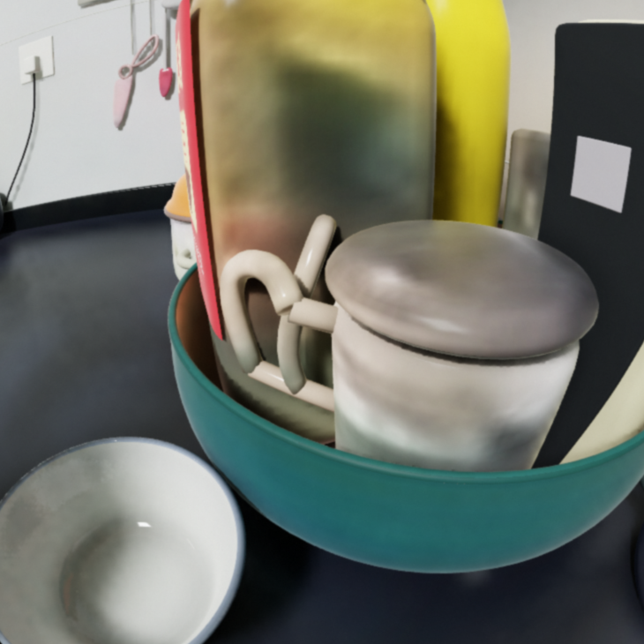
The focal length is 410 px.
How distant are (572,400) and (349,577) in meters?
0.12

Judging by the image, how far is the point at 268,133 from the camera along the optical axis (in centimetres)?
11.8

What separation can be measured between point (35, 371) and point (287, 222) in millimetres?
276

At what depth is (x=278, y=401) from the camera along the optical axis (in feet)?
0.55

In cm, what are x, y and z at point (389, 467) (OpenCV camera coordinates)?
(1.7, 3.7, 10.0)

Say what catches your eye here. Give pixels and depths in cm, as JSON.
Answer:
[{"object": "teal round container", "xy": [447, 505], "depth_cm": 9.9}, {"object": "white bowl", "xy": [85, 593], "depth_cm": 12.7}]

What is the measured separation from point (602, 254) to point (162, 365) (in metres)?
0.28

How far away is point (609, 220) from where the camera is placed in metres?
0.11

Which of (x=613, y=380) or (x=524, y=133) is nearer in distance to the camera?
(x=613, y=380)

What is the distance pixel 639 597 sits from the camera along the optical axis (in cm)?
11.7

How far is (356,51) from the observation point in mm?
113

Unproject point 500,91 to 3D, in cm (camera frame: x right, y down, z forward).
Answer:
(9.9, -12.7, 18.9)

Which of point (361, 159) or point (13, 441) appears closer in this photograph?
point (361, 159)

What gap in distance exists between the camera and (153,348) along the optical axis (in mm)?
310

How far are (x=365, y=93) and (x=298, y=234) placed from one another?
0.05 metres

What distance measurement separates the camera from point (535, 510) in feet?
0.32

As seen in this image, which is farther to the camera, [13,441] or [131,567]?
[13,441]

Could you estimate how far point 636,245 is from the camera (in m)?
0.10
